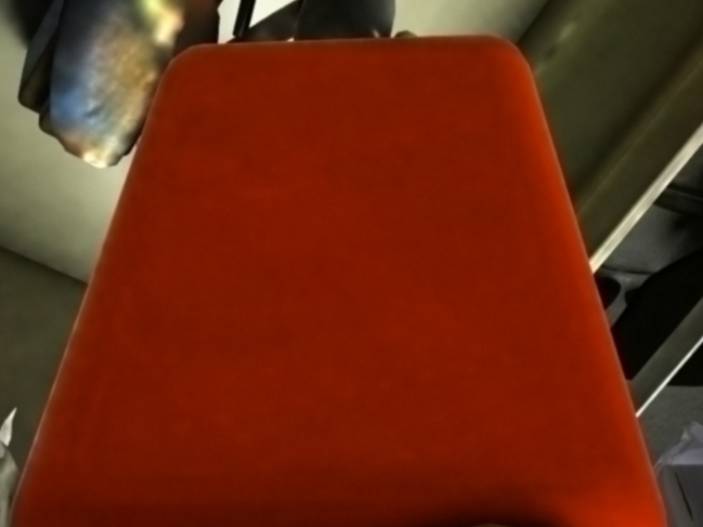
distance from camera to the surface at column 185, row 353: 94 millimeters
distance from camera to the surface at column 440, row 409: 88 millimeters
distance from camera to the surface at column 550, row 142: 128 millimeters
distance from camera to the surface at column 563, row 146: 422 millimeters
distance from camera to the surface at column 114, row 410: 89 millimeters
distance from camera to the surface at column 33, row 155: 439 millimeters
